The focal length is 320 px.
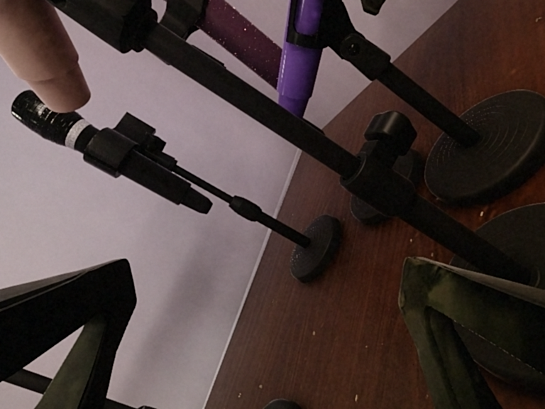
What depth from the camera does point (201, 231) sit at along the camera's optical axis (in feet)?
2.330

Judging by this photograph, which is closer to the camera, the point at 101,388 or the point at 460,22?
the point at 101,388

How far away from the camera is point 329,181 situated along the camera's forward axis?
58.7 cm

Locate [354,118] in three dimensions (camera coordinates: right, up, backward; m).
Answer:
(0.166, 0.175, -0.644)

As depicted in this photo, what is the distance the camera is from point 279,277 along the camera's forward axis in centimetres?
56.1

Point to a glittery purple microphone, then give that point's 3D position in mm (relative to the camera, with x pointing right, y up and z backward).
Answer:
(250,53), at (-23, 156, -328)

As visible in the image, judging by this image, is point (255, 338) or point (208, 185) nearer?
point (208, 185)

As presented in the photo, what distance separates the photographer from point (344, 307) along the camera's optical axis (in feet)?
1.171

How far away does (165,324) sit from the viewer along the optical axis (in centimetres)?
61.3

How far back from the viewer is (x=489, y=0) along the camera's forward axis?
0.421 metres

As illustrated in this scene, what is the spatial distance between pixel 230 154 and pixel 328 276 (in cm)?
49.0

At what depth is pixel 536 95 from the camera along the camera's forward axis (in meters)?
0.253

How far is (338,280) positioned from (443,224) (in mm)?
244

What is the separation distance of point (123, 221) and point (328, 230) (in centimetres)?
42.8

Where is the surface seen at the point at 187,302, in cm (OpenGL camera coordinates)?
(-17.2, -19.8, -64.4)

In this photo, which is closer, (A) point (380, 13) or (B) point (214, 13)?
(B) point (214, 13)

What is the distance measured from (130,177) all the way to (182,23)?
176 mm

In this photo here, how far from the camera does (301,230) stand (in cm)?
58.6
